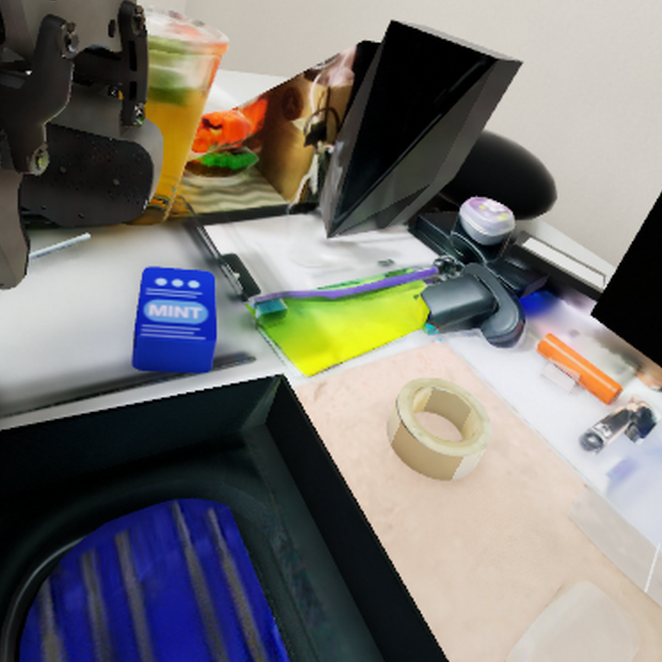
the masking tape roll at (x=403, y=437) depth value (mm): 296
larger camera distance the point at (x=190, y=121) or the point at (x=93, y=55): point at (x=190, y=121)
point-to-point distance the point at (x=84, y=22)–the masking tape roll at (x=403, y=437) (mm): 233
